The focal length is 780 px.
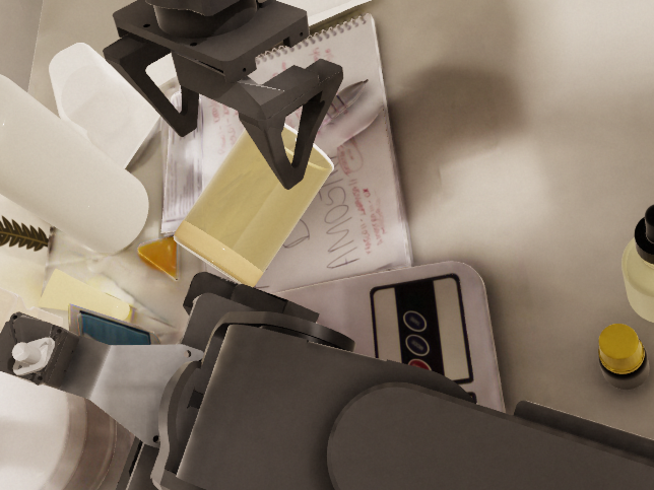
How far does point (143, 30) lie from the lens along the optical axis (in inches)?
17.44

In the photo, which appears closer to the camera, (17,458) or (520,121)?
(17,458)

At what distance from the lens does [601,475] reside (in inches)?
8.35

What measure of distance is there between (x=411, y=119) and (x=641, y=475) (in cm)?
38.9

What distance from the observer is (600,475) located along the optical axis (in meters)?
0.212

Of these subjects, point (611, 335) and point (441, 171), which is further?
point (441, 171)

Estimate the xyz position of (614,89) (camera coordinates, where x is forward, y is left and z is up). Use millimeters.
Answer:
(512, -188, 102)

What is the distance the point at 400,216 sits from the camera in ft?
1.726

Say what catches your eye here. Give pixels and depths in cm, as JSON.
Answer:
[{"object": "large white plastic bottle", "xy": [48, 182], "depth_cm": 53.8}, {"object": "wide round jar", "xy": [77, 487], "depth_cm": 48.1}]

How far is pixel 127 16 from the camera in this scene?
0.456 meters

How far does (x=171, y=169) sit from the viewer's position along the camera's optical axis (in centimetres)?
61.9

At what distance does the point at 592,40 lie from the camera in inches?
20.99

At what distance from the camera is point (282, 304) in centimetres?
40.6

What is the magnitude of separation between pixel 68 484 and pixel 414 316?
0.234m

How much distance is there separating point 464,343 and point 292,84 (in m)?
0.181

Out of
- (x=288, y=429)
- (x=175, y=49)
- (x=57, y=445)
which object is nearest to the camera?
(x=288, y=429)

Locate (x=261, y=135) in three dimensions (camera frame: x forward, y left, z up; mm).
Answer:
(426, 36, 59)

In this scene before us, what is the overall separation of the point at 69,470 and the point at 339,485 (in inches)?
11.40
